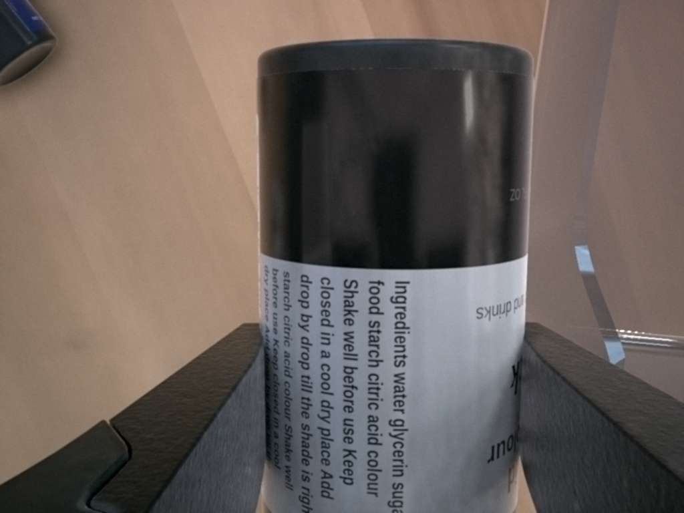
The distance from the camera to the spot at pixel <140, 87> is 19.1 centimetres.
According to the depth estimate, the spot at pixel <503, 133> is 8.7 centimetres from the camera.
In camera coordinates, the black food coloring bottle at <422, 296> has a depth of 8.6 centimetres.
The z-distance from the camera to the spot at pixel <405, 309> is 8.6 centimetres.
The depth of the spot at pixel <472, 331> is 8.8 centimetres.
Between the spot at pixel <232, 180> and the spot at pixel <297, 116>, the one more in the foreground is the spot at pixel <297, 116>.
